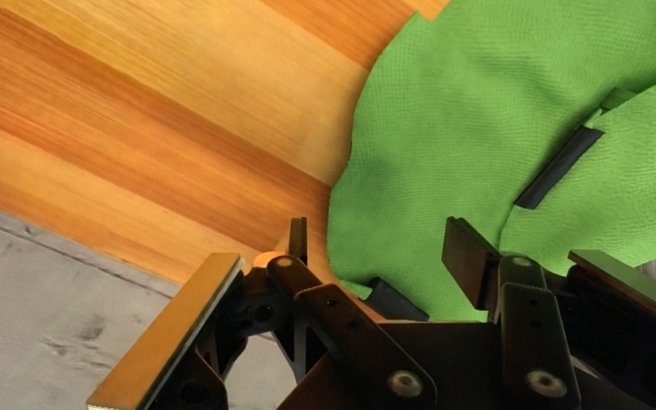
Out of pixel x=214, y=20 and pixel x=67, y=219, which one is the farther away?
pixel x=67, y=219
Which is nearest the camera out of pixel x=566, y=270 and pixel x=531, y=94?
pixel x=531, y=94
I want to know how far pixel x=234, y=338 is from the camera. Measure in mm. Digits only.
112
I'm checking: pixel x=367, y=125 further than 300 mm from the camera?
no
